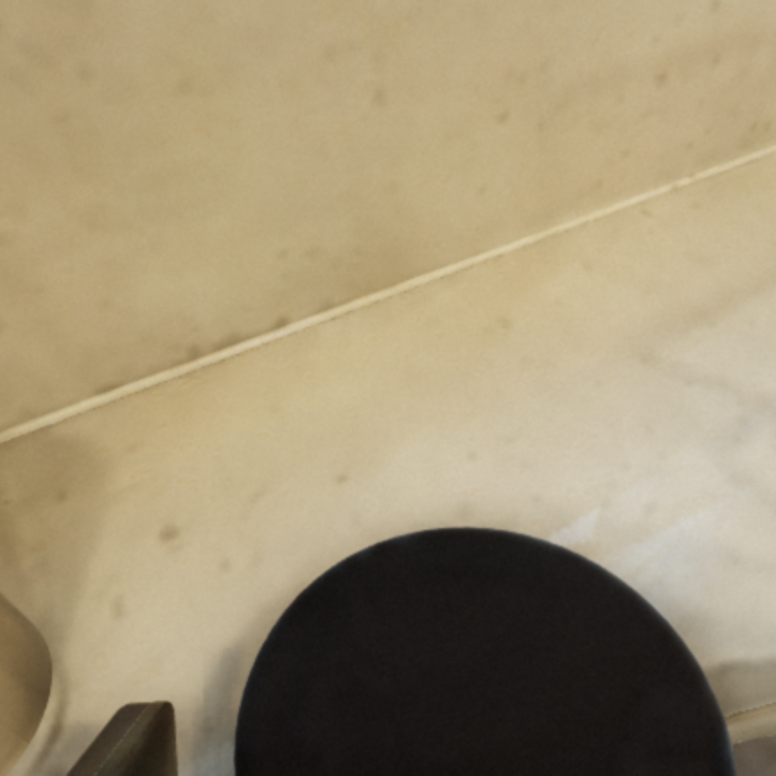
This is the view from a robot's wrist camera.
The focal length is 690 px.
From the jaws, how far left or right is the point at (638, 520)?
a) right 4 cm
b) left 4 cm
a
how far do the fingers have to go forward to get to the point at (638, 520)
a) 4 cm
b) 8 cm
a
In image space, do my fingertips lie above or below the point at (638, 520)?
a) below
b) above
a
